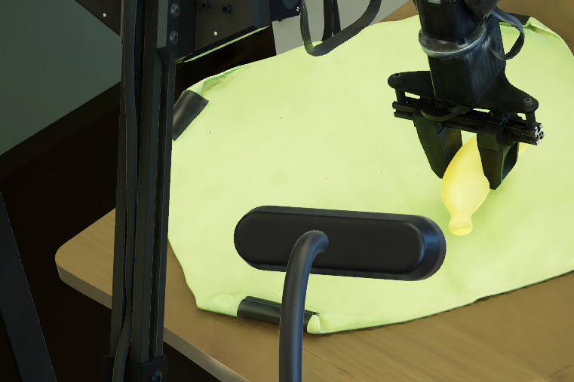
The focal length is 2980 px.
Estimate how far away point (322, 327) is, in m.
1.801
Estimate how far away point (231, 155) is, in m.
1.946
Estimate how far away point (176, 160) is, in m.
1.949
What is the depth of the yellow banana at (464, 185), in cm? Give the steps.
Physical span ≈ 2.9 cm
Opposite edges: (441, 191), (487, 180)
Span in the image = √((487 − 441)² + (191 − 180)²) = 47 px
Distance from the camera = focal length × physical span ÷ span in the image = 2980 × 2.9 ÷ 47 = 183.9 cm
